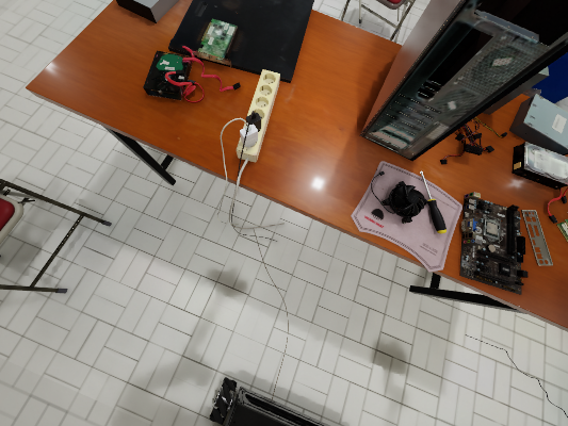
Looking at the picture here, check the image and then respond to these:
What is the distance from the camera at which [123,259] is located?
3.792 feet

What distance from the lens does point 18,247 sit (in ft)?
3.639

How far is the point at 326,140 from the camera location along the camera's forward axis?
24.64 inches

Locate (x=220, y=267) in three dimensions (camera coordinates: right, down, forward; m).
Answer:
(-0.388, 0.329, 1.204)

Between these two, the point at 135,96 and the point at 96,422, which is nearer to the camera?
the point at 135,96

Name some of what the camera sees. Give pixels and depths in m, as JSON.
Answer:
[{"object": "silver optical drive", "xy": [540, 112], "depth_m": 0.691}, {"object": "green expansion card", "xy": [215, 34], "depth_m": 0.640}, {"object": "black motherboard", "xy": [493, 232], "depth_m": 0.593}, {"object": "black cpu cooler", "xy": [405, 205], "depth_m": 0.553}]

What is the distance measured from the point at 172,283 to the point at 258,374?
0.687m

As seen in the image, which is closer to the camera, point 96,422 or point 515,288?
point 515,288

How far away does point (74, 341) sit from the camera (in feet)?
3.386

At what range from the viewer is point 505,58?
0.352 metres

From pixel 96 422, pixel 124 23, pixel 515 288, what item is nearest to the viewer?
pixel 515 288

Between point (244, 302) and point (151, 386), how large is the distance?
1.968 ft

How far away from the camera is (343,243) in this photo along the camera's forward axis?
1.327 meters

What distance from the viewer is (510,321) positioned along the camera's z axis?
132.0 cm

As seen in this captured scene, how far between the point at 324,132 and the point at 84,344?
1553 millimetres

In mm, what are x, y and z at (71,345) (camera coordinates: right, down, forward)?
(-1111, 693, 1026)

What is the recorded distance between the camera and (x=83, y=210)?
1.198 metres

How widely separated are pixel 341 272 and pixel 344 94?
3.215ft
